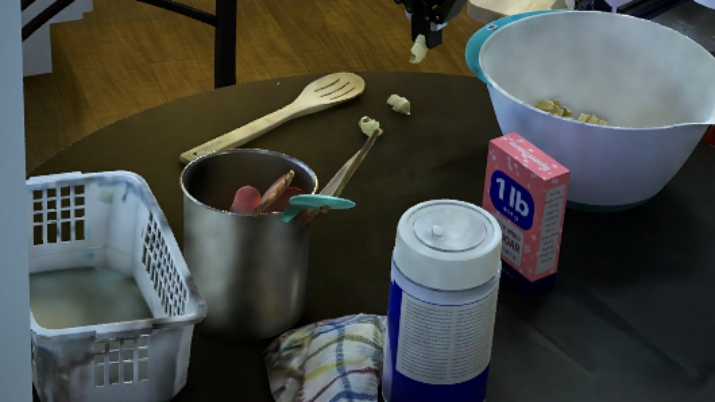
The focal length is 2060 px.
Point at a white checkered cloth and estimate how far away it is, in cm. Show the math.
Location: (315, 398)
Edge pixels: (267, 369), (380, 381)
Apparent span = √((380 − 267)² + (381 − 369)²) = 114 px
Actual span ≈ 12.2 cm
Depth = focal length × actual span ÷ apparent span = 2060 × 12.2 ÷ 114 = 220.5 cm
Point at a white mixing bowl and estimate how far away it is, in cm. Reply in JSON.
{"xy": [619, 85], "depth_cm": 256.5}
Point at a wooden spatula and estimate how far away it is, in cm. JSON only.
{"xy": [321, 99], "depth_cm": 261.7}
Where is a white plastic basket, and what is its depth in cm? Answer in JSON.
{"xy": [107, 341], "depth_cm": 202.3}
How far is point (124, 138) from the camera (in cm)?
251.7
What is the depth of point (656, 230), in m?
2.435
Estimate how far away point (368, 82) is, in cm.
267.9
